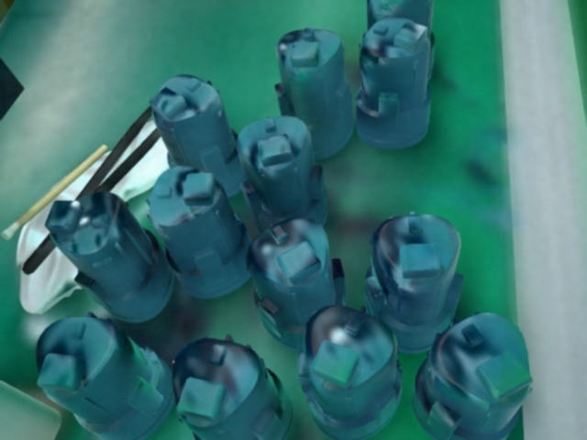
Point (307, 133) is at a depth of 28.0 cm.
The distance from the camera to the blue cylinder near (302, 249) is 23.6 cm.
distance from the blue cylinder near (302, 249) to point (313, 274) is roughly 1.1 cm
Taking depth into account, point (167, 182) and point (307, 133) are 7.2 cm apart.
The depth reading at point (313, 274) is 23.6 cm.
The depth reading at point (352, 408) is 22.8 cm.
